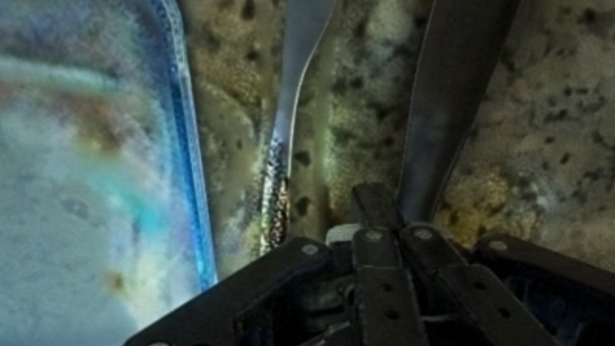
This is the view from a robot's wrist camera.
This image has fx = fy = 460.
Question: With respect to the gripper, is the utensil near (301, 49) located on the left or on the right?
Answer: left

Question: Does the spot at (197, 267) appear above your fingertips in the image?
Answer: no

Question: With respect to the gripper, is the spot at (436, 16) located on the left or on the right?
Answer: right

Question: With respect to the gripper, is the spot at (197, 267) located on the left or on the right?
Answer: left

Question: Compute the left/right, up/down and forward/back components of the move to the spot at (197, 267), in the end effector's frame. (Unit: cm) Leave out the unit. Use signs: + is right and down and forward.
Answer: [-6.6, 3.1, 0.8]

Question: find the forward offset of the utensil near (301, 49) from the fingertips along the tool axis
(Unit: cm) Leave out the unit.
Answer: 1.5

